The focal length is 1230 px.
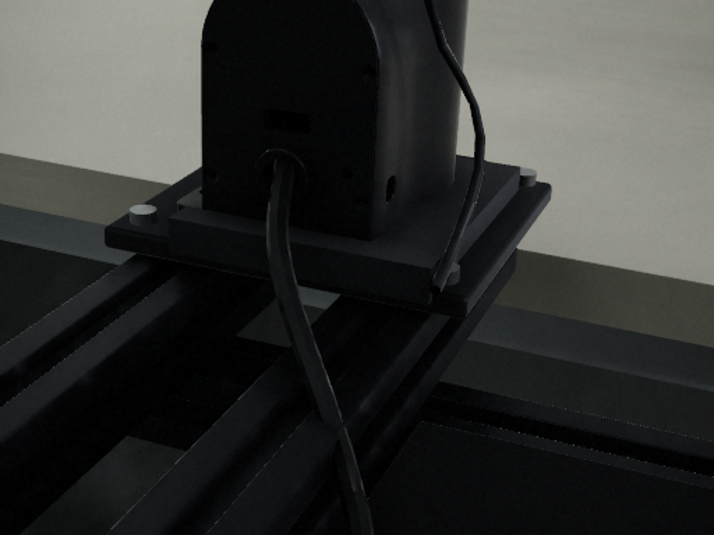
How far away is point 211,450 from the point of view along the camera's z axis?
0.973ft

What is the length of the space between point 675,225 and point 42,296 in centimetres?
73.8

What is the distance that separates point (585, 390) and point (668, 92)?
2.074 feet

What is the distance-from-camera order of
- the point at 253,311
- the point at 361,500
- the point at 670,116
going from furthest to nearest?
the point at 670,116 > the point at 253,311 > the point at 361,500

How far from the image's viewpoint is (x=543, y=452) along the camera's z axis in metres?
0.35

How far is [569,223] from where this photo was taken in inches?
19.48

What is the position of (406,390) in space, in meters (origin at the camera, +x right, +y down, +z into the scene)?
(0.015, 0.037, 0.365)

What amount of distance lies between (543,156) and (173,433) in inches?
9.64

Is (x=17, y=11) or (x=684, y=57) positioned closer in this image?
(x=684, y=57)

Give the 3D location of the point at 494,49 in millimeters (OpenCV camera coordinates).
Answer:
(84, -133, 751)

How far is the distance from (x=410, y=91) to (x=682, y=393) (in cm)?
91.8

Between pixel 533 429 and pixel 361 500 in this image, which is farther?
pixel 533 429

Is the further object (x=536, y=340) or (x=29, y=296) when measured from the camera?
(x=29, y=296)

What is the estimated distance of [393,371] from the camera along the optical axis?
343 millimetres

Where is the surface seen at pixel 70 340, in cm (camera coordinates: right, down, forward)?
(-8.2, 2.1, 35.5)

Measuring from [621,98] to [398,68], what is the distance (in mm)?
328

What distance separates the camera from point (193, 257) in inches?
15.27

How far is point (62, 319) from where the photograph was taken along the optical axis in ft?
1.17

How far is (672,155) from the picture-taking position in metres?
0.58

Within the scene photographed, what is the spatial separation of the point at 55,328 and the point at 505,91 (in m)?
0.37

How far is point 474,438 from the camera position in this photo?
351 millimetres

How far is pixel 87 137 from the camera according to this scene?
0.57 m

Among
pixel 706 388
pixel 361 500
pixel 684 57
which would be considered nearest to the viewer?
pixel 361 500
